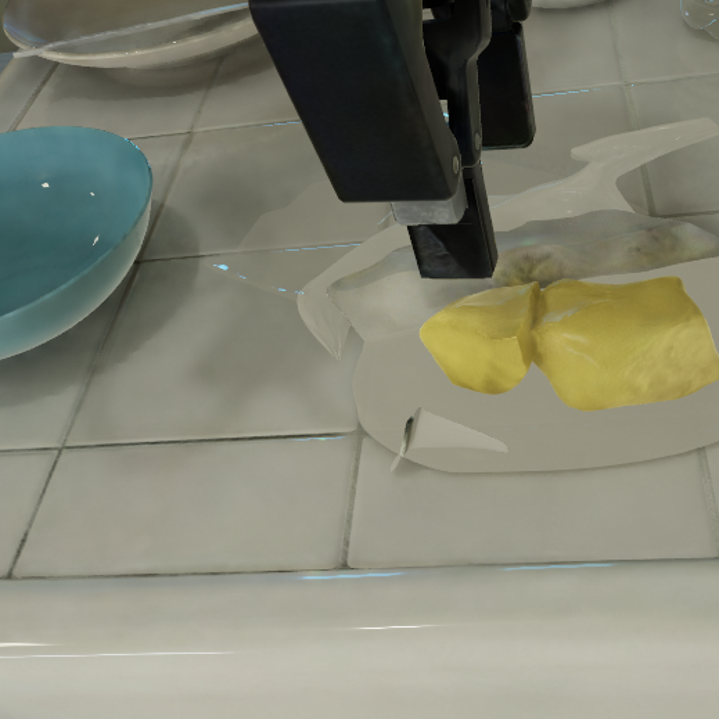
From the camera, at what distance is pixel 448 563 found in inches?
10.74

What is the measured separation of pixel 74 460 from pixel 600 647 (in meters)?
0.194

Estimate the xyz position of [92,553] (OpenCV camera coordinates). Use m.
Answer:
(-0.087, 0.064, 0.299)

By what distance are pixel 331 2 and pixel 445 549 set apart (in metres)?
0.164

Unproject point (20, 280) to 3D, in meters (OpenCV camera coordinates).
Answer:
(-0.150, -0.034, 0.415)

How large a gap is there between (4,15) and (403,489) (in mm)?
439

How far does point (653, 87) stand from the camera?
0.453 metres

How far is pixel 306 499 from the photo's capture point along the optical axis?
0.300 meters

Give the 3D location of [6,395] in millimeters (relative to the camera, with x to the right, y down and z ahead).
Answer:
(-139, 15, 367)

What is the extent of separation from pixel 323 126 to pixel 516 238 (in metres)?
0.189

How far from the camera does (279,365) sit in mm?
352

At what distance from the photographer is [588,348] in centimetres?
28.8

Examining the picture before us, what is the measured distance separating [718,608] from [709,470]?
5.2 centimetres

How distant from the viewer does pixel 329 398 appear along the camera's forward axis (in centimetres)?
33.4

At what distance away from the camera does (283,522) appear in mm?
295

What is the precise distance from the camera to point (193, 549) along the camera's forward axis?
0.293 metres

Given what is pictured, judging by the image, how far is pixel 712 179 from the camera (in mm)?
391

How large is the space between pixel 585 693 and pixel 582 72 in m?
0.327

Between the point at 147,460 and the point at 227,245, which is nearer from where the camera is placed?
the point at 147,460
